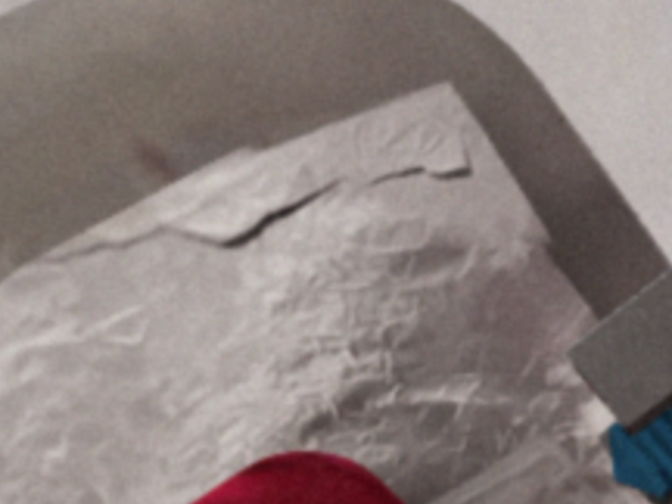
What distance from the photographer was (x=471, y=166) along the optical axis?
5.441ft

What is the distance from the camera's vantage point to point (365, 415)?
5.342 feet

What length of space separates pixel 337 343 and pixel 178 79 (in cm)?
8.4

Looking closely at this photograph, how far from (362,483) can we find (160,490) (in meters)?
0.10

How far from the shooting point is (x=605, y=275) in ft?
5.39

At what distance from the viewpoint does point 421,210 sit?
1653 mm

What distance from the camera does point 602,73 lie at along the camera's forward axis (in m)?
2.54

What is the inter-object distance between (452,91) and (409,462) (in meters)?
0.10

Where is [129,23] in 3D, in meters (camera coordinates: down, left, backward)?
(-0.056, 0.051, -1.684)

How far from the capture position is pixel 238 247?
5.418ft

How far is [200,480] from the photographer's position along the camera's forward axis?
5.323 ft

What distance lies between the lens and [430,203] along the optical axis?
1654 millimetres

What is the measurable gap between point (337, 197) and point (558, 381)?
0.07 m

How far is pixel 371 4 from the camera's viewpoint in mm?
1682

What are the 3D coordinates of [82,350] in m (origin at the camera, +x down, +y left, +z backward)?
(0.023, 0.061, -1.641)

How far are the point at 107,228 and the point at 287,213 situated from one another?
4.4 cm

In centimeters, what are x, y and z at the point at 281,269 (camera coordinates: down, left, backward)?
(0.4, 1.3, -164.8)
